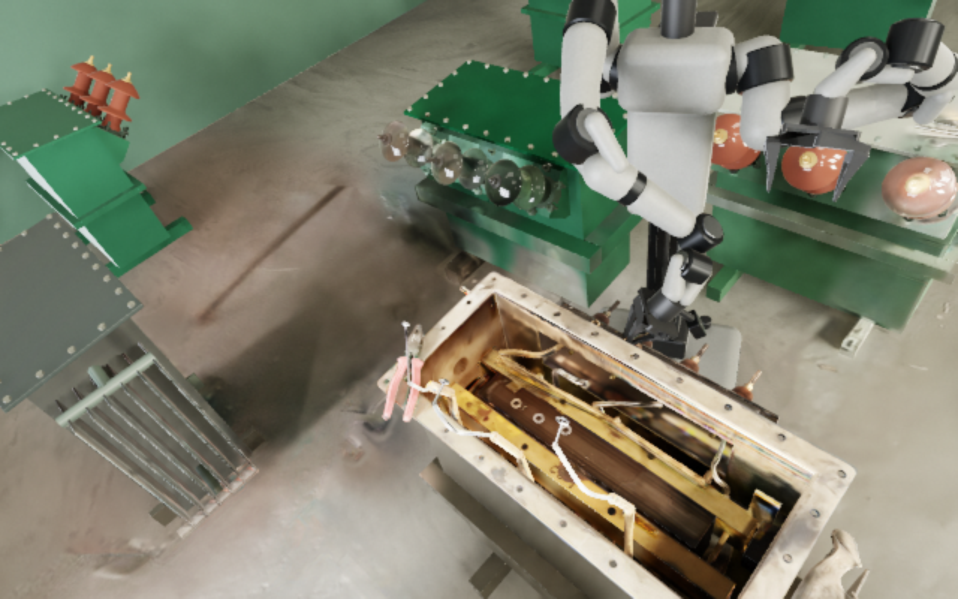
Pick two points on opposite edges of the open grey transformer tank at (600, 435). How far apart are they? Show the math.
Physical size ≈ 62.6 cm
Edges: (426, 435), (797, 435)
Size in the image = 797 − 426 = 371 px
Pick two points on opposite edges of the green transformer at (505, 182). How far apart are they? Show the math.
Physical size ≈ 99.7 cm
Edges: (443, 79), (580, 305)
Size in the image = √((580 − 443)² + (305 − 79)²) = 264 px
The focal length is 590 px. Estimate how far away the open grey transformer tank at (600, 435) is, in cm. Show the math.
Distance from the camera = focal length × physical size ÷ size in the image = 590 × 62.6 ÷ 371 = 99.6 cm
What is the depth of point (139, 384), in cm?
163.1
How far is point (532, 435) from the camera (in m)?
1.196
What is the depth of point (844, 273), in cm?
194.2
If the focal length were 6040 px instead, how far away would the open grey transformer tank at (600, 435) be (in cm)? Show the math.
Distance from the camera = focal length × physical size ÷ size in the image = 6040 × 62.6 ÷ 371 = 1019.1 cm
